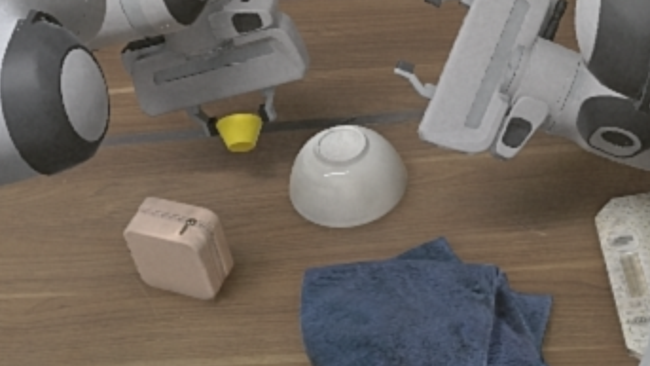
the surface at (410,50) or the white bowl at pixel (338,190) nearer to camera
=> The white bowl at pixel (338,190).
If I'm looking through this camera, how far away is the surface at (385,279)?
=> 4.3ft.
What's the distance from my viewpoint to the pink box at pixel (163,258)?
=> 4.4ft.
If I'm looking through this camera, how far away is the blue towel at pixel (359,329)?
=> 4.0ft.
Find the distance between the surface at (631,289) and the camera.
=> 4.2ft.
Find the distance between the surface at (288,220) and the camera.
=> 4.7ft.
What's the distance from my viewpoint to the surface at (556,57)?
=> 4.0ft.
